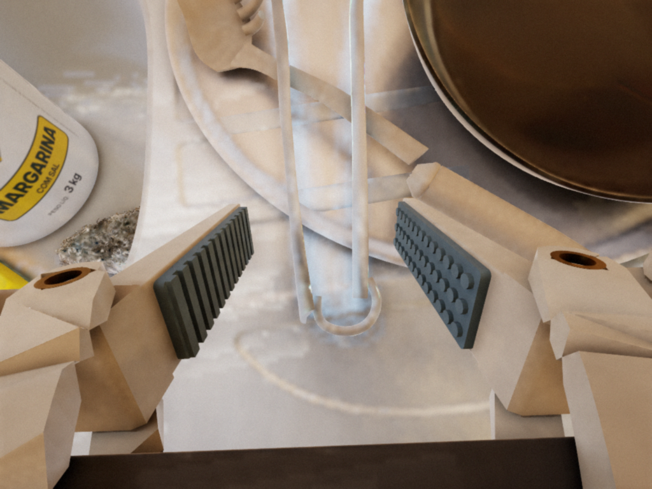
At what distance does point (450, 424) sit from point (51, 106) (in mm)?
394

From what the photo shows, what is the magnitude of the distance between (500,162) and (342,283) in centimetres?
10.7

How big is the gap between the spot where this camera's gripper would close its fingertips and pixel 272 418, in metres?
0.09

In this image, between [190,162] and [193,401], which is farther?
[190,162]

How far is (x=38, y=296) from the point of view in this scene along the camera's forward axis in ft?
0.11

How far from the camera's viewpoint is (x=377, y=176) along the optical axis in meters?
0.14

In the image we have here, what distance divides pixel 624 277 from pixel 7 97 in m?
0.34

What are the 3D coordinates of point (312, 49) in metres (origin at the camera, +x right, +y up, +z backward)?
(-0.008, 0.121, -0.158)

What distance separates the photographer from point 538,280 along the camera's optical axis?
0.04m

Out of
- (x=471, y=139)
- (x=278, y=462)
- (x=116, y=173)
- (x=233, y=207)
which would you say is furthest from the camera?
(x=116, y=173)

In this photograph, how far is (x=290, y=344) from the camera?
0.12 meters

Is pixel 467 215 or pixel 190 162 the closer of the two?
pixel 467 215

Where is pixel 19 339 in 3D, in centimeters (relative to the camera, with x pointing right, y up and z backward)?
(-3.2, -1.0, -2.7)

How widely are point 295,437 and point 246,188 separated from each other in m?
0.12

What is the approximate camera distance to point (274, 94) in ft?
0.50

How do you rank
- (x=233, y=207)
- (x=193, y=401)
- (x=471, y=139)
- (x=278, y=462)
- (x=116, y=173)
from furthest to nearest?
(x=116, y=173), (x=471, y=139), (x=193, y=401), (x=233, y=207), (x=278, y=462)

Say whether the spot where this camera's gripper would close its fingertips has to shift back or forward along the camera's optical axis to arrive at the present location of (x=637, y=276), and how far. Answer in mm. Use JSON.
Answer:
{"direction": "back", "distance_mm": 63}

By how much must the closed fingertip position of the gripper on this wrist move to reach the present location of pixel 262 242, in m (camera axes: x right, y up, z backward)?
(-0.032, -0.007, -0.029)

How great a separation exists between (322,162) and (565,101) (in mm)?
134

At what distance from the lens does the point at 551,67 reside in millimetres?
140

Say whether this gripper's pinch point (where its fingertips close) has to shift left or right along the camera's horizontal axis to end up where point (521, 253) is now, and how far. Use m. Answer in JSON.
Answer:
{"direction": "right", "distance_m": 0.081}

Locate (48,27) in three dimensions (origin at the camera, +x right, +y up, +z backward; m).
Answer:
(-0.265, 0.207, -0.245)

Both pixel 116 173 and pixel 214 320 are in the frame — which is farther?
pixel 116 173

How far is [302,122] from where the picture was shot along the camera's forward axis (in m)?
0.15

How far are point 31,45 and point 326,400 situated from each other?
42.3cm

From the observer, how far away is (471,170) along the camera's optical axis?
13.8cm

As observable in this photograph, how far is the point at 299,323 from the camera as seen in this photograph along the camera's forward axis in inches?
4.81
